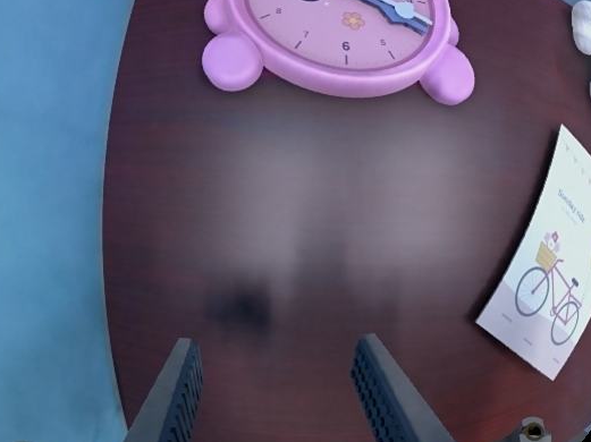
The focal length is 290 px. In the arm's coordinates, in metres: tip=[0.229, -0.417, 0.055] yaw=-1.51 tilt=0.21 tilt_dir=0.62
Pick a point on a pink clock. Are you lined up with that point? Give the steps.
Pink clock: pixel (351, 16)
Where the gripper would land: (283, 289)
Offset right in the image ≈ 0.050 m
Offset up in the image ≈ 0.181 m
Image right, in the arm's axes = (cos(yaw), sin(yaw)) = (cos(-1.51), sin(-1.51)) = (0.061, -0.998)
Image up, in the arm's axes = (-sin(yaw), cos(yaw)) = (0.998, 0.061)
Move = offset right * image right + offset up * image up = 0.050 * (0.061, -0.998) + 0.181 * (0.998, 0.061) = (0.184, -0.039) m
Target = tip + move = (0.229, -0.417) + (0.184, -0.039) = (0.413, -0.456) m
Length of the move = sqrt(0.184^2 + (-0.039)^2) = 0.188 m
Lined up (within 0.02 m)? 0.188 >= 0.02, so no
